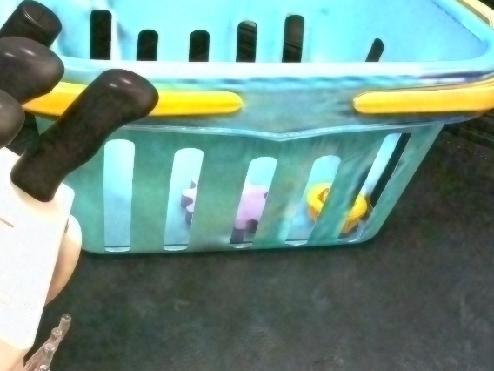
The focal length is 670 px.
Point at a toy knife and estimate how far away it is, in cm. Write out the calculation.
Position in the image: (101, 109)
Endpoints: (63, 112), (98, 151)
Size in the image = √((98 − 63)² + (151 − 112)²) = 52 px
Real size ≈ 1.6 cm
Depth = focal length × real size / size in the image = 670 × 1.6 / 52 = 20.6 cm
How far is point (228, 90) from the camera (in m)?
0.269
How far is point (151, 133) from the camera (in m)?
0.295
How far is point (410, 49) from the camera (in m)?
0.384
